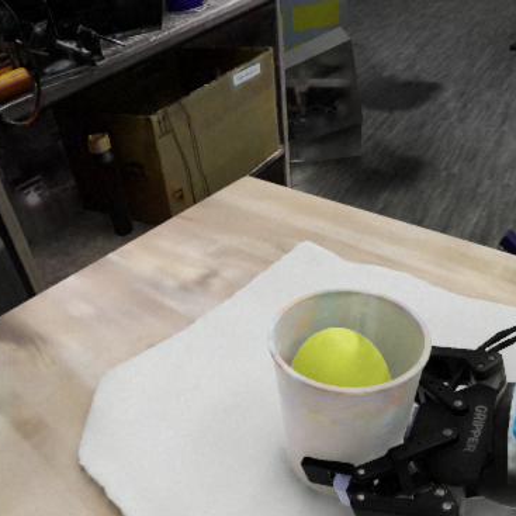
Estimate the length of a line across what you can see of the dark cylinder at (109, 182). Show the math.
Real size ≈ 19.9 cm
Edge pixels: (101, 153), (124, 236)
Size in the image = √((124 − 101)² + (236 − 153)²) = 86 px
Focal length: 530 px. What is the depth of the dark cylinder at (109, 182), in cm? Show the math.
Distance = focal length × real size ÷ size in the image = 530 × 19.9 ÷ 86 = 122.6 cm
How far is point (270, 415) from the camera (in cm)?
44.5
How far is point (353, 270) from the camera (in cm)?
55.4
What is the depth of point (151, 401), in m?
0.47
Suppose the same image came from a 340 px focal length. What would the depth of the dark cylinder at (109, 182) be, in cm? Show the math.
Distance = focal length × real size ÷ size in the image = 340 × 19.9 ÷ 86 = 78.7 cm
